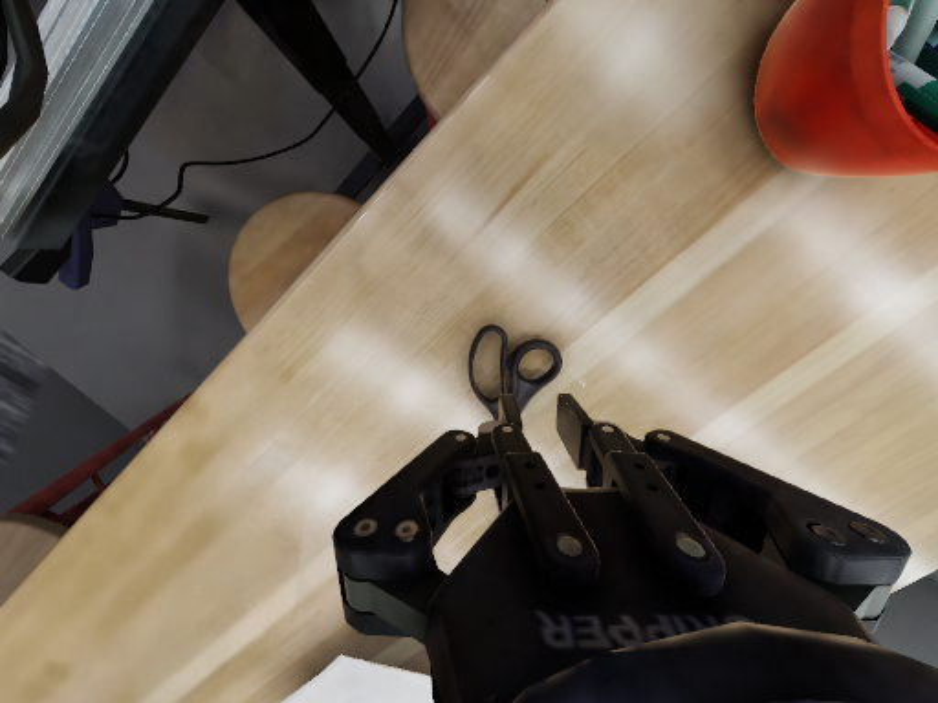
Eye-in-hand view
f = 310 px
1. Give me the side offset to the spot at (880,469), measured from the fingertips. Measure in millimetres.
To line the gripper up with the spot at (880,469), it needs to move 319 millimetres right.
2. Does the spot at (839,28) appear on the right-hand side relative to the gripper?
yes
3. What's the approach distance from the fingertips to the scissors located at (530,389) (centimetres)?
The along-axis distance from the fingertips to the scissors located at (530,389) works out to 7.0 centimetres.
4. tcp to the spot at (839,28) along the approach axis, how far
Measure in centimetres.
The fingertips would draw even with the spot at (839,28) after a forward move of 1.6 centimetres.
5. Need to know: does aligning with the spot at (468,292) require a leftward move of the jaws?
yes
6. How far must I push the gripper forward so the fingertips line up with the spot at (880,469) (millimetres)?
The axial distance from the jaws to the spot at (880,469) is 82 millimetres.
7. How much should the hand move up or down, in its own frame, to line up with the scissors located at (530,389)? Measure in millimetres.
The up/down offset of the scissors located at (530,389) from the tool axis, in the gripper frame, is 17 millimetres down.
